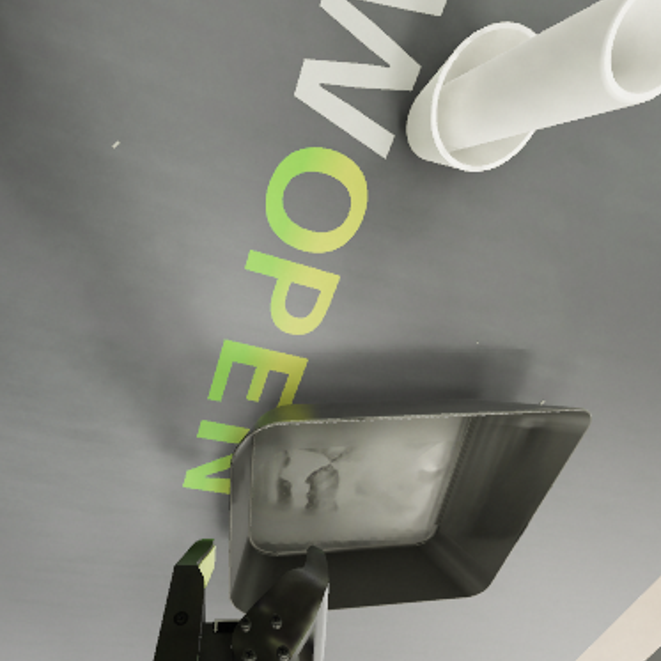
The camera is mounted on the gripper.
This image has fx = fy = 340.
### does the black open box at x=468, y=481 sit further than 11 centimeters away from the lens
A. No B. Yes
B

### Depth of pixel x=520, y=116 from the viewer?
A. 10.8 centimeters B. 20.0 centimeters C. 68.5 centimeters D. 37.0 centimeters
A

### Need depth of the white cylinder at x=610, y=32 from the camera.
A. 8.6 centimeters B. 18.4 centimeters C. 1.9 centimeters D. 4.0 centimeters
A

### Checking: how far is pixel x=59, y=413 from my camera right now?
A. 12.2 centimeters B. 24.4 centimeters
A

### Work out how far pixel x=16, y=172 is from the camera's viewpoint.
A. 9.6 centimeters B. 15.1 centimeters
A

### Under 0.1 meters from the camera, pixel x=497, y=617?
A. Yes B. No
B

